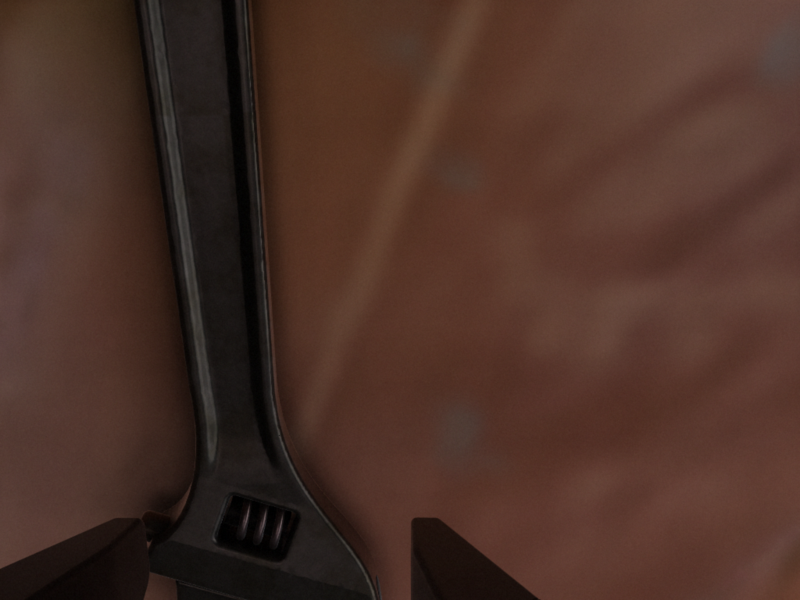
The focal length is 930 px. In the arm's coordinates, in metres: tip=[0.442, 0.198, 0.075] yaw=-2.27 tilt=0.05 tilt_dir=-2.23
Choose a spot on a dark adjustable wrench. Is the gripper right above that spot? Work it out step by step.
Dark adjustable wrench: at (275, 549)
Spot straight below the gripper: (300, 359)
Offset right in the image ~ -0.006 m
Offset up in the image ~ -0.040 m
Image right, in the arm's axes = (cos(yaw), sin(yaw)) = (cos(-2.27), sin(-2.27)) = (-0.644, -0.765)
Image up, in the arm's axes = (-sin(yaw), cos(yaw)) = (0.765, -0.644)
Move = offset right * image right + offset up * image up = -0.006 * (-0.644, -0.765) + (-0.040) * (0.765, -0.644) = (-0.027, 0.030) m
Target = tip + move = (0.442, 0.198) + (-0.027, 0.030) = (0.415, 0.228) m
Length of the move = sqrt((-0.027)**2 + 0.030**2) = 0.040 m
Lined up (within 0.02 m)? 0.040 >= 0.02, so no
